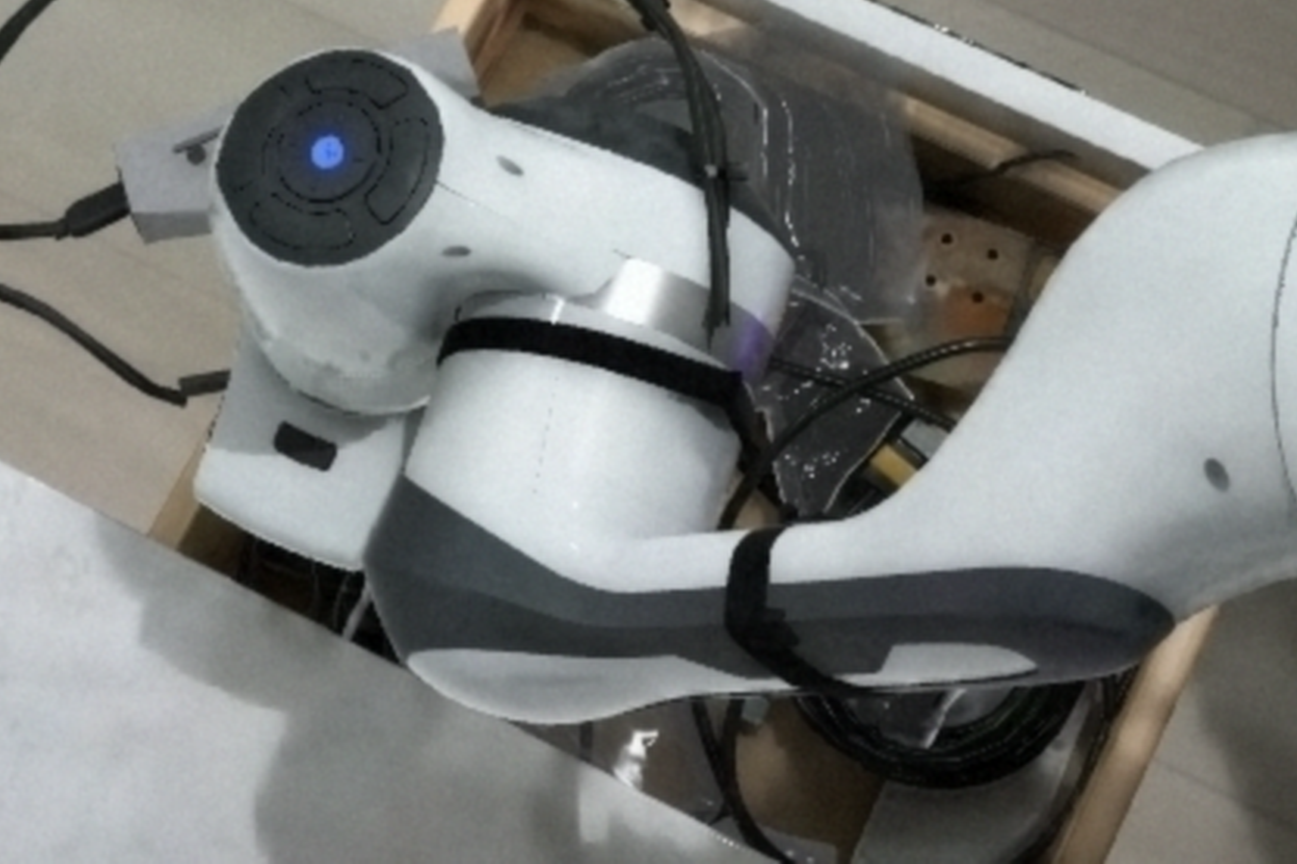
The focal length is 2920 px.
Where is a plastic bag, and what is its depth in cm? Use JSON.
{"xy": [809, 120], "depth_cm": 127.2}
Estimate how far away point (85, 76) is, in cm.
223.7
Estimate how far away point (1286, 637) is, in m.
2.017
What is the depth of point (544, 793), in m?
1.094
